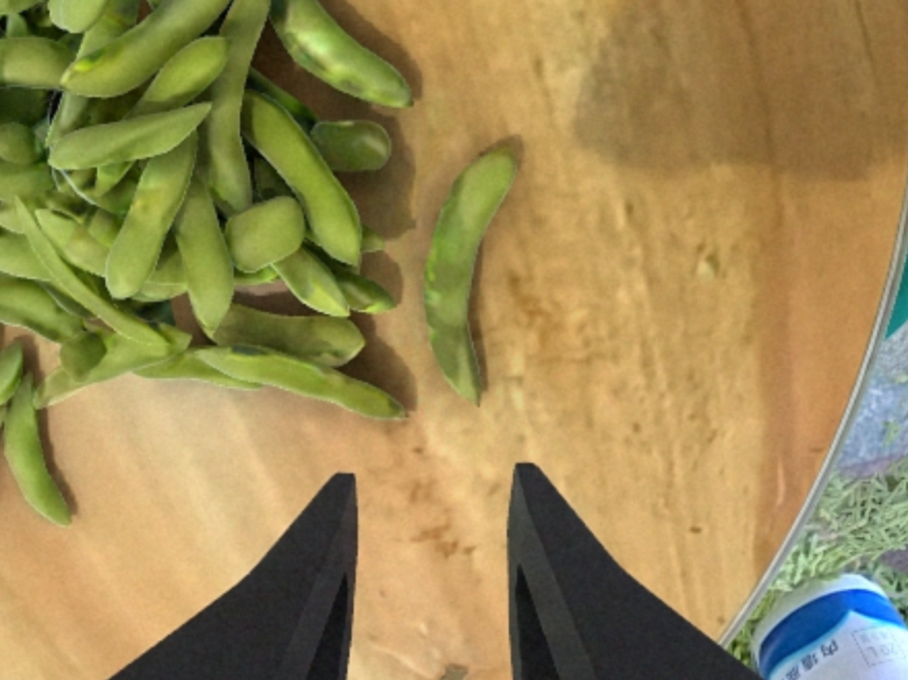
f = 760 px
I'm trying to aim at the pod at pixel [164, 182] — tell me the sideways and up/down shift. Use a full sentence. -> To face the pod at pixel [164, 182] head-on, the hand should translate 60 mm left and 25 mm up.
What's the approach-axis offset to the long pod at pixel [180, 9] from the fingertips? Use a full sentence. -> Along the tool axis, the long pod at pixel [180, 9] sits beyond the tool tip by 80 mm.
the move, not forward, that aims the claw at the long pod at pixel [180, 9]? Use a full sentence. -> For the TCP to aim directly at the long pod at pixel [180, 9], the required in-plane correction is 57 mm left and 62 mm up.
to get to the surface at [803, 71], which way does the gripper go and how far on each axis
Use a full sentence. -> The end effector reaches the surface at [803, 71] with its fingertips after moving 94 mm right, 45 mm up and 100 mm forward.
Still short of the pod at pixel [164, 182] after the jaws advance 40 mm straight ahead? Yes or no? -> yes
